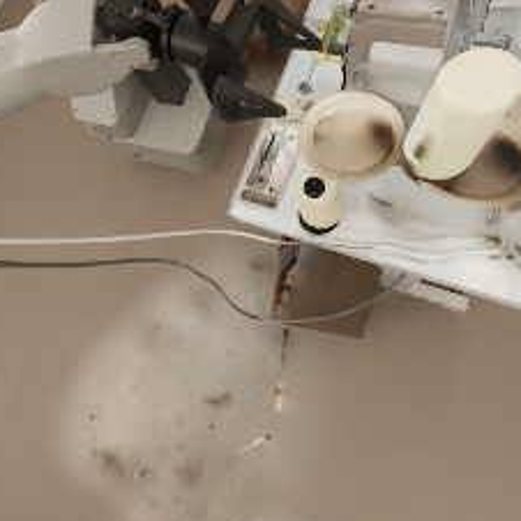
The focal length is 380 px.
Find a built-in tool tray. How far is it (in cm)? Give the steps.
Location: (282, 153)
Endpoints: (249, 156), (292, 172)
Span in the image = √((292 − 249)² + (172 − 156)²) = 46 px
Real span ≈ 9.0 cm
Distance from the camera = focal length × real span / span in the image = 380 × 9.0 / 46 = 74.3 cm
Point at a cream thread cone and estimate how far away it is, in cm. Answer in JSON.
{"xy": [478, 97], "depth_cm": 28.8}
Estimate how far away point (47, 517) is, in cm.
136.5
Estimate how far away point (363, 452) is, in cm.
118.1
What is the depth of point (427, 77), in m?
0.524
